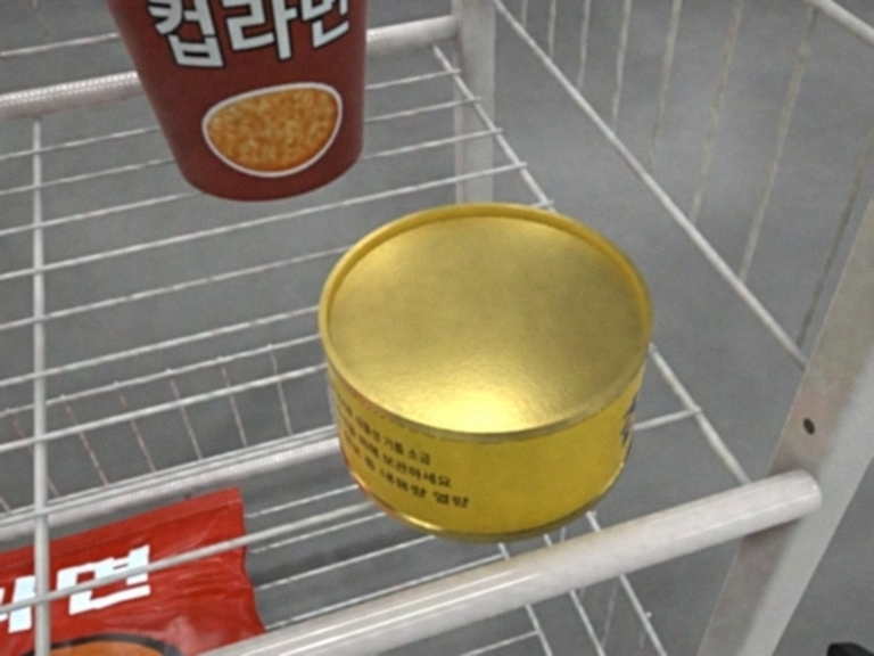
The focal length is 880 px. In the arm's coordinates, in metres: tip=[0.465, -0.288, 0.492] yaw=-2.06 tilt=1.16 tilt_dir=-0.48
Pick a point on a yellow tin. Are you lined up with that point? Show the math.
Yellow tin: pixel (502, 372)
Going straight down, the gripper lands: below the image
Error right in the image ≈ 0.012 m
Error up in the image ≈ 0.080 m
Image right, in the arm's axes = (cos(yaw), sin(yaw)) = (cos(-2.06), sin(-2.06)) = (-0.470, -0.883)
Image up, in the arm's axes = (-sin(yaw), cos(yaw)) = (0.883, -0.470)
Move = error right × image right + error up × image up = 0.012 × (-0.470, -0.883) + 0.080 × (0.883, -0.470) = (0.065, -0.048) m
Goal = tip + move = (0.465, -0.288) + (0.065, -0.048) = (0.530, -0.336) m
Length of the move = √(0.065² + (-0.048)²) = 0.081 m
Lined up (within 0.02 m)? 0.081 ≥ 0.02, so no
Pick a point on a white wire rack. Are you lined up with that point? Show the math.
White wire rack: pixel (843, 351)
Going straight down, the gripper lands: below the image
Error right in the image ≈ 0.081 m
Error up in the image ≈ 0.078 m
Image right, in the arm's axes = (cos(yaw), sin(yaw)) = (cos(-2.06), sin(-2.06)) = (-0.470, -0.883)
Image up, in the arm's axes = (-sin(yaw), cos(yaw)) = (0.883, -0.470)
Move = error right × image right + error up × image up = 0.081 × (-0.470, -0.883) + 0.078 × (0.883, -0.470) = (0.031, -0.108) m
Goal = tip + move = (0.465, -0.288) + (0.031, -0.108) = (0.496, -0.396) m
Length of the move = √(0.031² + (-0.108)²) = 0.112 m
Lined up (within 0.02 m)? 0.112 ≥ 0.02, so no
